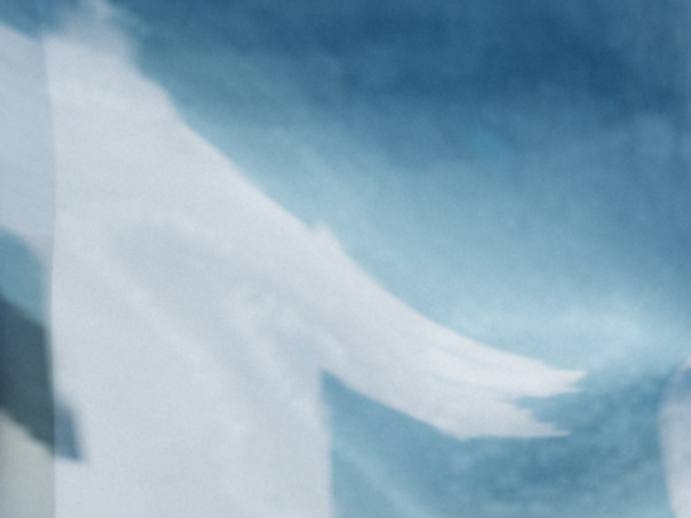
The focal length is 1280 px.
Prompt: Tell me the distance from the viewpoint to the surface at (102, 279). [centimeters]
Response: around 9.0 cm

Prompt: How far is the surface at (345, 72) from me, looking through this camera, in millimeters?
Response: around 87 mm

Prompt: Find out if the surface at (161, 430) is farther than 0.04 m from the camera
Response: yes

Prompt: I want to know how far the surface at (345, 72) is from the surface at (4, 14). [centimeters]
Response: around 2.4 cm

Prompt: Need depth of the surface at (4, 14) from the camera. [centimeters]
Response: around 9.0 cm

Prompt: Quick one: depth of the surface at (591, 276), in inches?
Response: around 3.6 in

